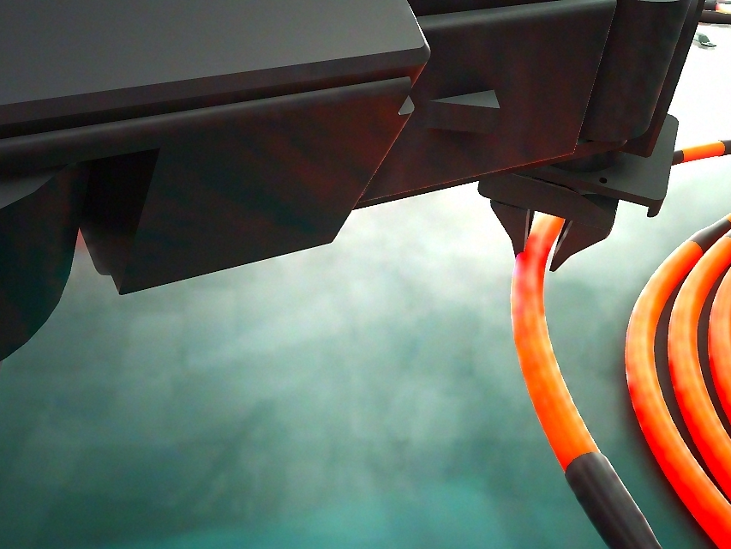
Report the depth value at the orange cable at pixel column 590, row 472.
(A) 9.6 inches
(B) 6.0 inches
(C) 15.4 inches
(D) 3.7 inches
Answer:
C
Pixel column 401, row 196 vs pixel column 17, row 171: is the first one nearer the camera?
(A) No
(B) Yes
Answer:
A
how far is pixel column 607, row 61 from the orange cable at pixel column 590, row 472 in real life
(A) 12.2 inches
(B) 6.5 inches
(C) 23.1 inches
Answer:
B
